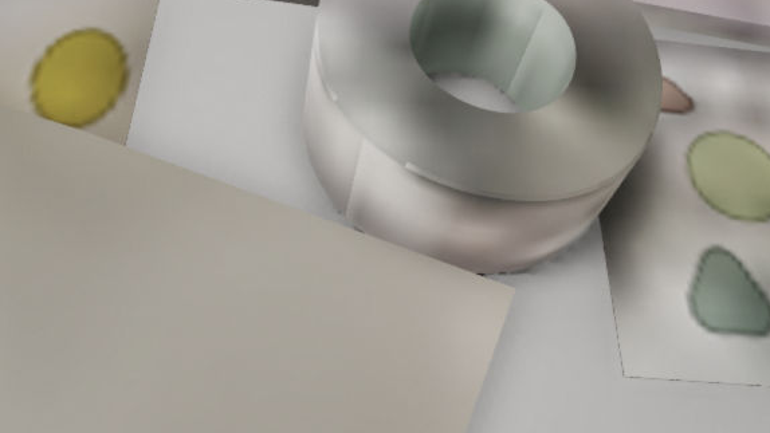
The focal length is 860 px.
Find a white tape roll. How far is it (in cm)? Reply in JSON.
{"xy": [549, 18], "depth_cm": 16.7}
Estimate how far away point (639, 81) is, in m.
0.158
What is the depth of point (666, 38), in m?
0.208
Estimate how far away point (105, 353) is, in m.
0.135
